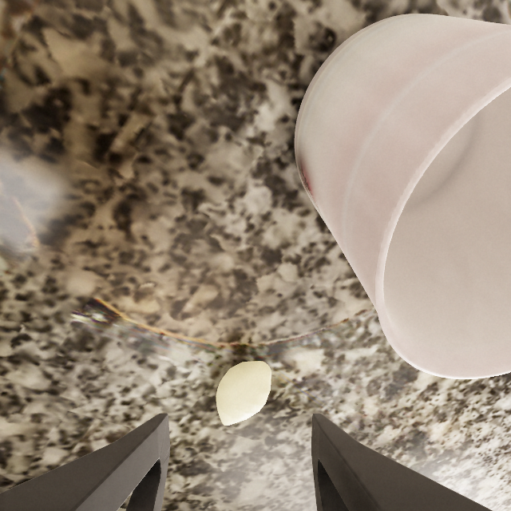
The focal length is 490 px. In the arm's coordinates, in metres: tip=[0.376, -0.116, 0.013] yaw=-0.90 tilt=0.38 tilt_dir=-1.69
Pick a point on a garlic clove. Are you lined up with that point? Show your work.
Garlic clove: pixel (243, 379)
Where the gripper would land: (198, 297)
Error right in the picture ≈ 0.015 m
Error up in the picture ≈ -0.037 m
Picture right, in the arm's axes = (cos(yaw), sin(yaw)) = (cos(-0.90), sin(-0.90)) = (0.622, -0.783)
Picture up, in the arm's axes = (-sin(yaw), cos(yaw)) = (0.783, 0.622)
Move = error right × picture right + error up × picture up = 0.015 × (0.622, -0.783) + (-0.037) × (0.783, 0.622) = (-0.020, -0.035) m
Target = tip + move = (0.376, -0.116) + (-0.020, -0.035) = (0.356, -0.151) m
Distance to move = √((-0.020)² + (-0.035)²) = 0.040 m
Lined up (within 0.02 m)? 0.040 ≥ 0.02, so no
